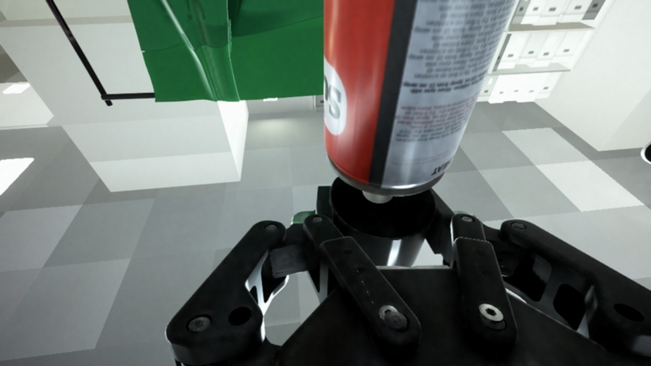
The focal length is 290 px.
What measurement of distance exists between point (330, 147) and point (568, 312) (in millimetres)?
103

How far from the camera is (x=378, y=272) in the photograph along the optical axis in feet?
0.28

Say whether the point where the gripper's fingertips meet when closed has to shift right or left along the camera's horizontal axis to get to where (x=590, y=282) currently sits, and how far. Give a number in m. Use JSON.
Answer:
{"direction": "right", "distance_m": 0.055}

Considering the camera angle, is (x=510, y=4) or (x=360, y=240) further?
(x=360, y=240)

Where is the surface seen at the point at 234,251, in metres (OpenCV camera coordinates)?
(-0.032, 0.024, 0.101)

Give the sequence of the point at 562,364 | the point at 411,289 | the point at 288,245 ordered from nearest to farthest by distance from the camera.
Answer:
1. the point at 562,364
2. the point at 411,289
3. the point at 288,245

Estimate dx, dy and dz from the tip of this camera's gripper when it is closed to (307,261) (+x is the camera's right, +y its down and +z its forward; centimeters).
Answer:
(-3.5, 2.4, -4.9)

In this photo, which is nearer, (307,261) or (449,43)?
(449,43)

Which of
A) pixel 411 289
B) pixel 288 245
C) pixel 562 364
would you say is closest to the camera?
pixel 562 364

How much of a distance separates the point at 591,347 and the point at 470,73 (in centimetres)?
7.4

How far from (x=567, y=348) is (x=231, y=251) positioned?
98 millimetres

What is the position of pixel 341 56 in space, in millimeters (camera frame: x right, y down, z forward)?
(4, -36, 81)

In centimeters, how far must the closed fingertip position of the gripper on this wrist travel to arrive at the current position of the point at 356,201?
1.1

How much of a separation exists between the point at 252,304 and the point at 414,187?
67 millimetres

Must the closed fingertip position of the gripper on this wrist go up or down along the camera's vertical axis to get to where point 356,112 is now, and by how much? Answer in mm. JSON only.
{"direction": "up", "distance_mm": 30}

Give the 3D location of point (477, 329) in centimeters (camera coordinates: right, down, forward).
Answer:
(3.6, 3.5, 6.9)

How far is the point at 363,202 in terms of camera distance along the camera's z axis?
182 millimetres

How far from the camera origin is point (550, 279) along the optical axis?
0.338 ft

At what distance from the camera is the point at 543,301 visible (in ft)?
0.35

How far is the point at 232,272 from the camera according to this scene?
0.301ft

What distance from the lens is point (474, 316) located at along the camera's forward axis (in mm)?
72

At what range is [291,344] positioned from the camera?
0.07m

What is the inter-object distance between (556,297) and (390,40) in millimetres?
105

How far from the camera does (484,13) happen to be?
0.215 ft

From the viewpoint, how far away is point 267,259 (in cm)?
11.6

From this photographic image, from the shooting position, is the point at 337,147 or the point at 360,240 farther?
the point at 360,240
